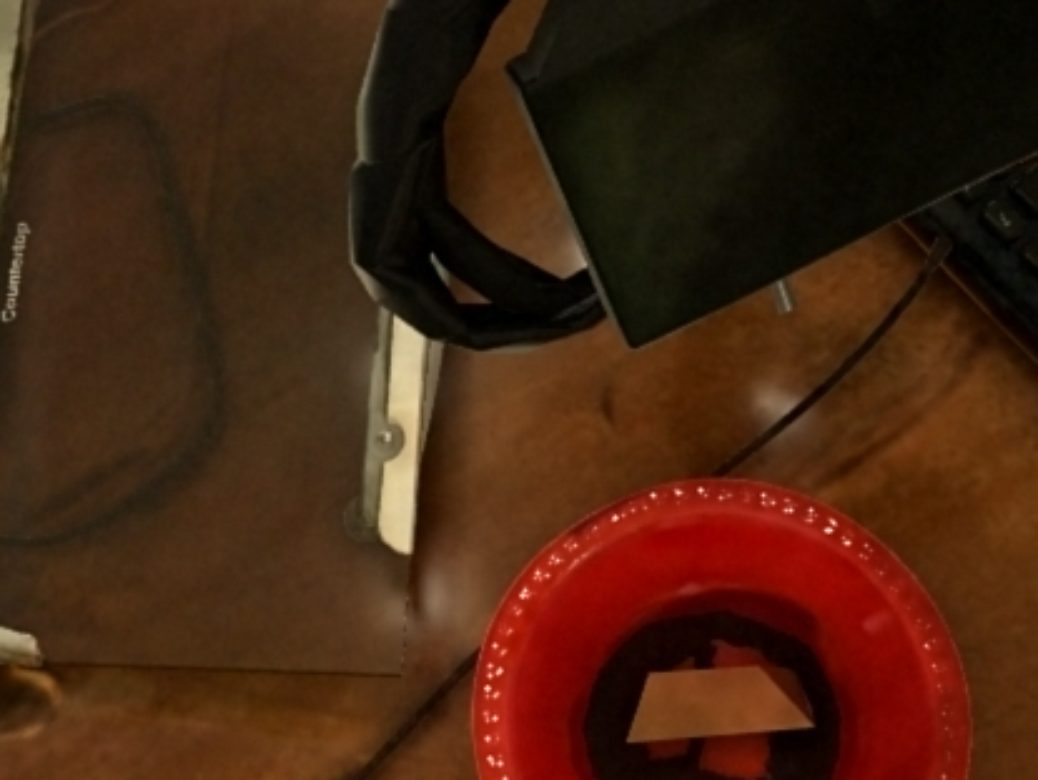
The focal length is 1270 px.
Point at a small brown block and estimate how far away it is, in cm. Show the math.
Location: (728, 711)
Endpoints: (637, 708), (804, 694)
Span in the image = √((804 − 637)² + (708 − 694)²) = 168 px
Actual span ≈ 5.5 cm
Distance from the camera = focal length × actual span / span in the image = 1270 × 5.5 / 168 = 41.6 cm
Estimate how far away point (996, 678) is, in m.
0.421
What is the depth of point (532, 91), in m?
0.148
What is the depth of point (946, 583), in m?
0.428
